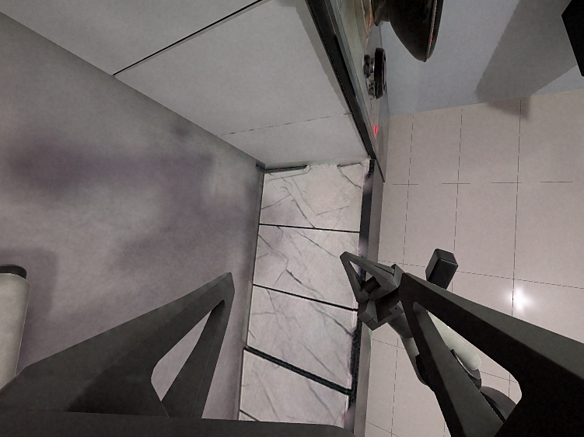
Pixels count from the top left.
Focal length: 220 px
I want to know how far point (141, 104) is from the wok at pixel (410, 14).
89.8 centimeters
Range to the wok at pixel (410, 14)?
54.1 centimeters
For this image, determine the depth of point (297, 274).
133.4 centimeters
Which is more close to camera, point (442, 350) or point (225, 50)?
point (442, 350)
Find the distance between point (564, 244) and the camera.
125.4 centimeters
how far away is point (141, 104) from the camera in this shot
80.5 centimeters
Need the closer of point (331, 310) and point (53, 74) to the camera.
point (53, 74)
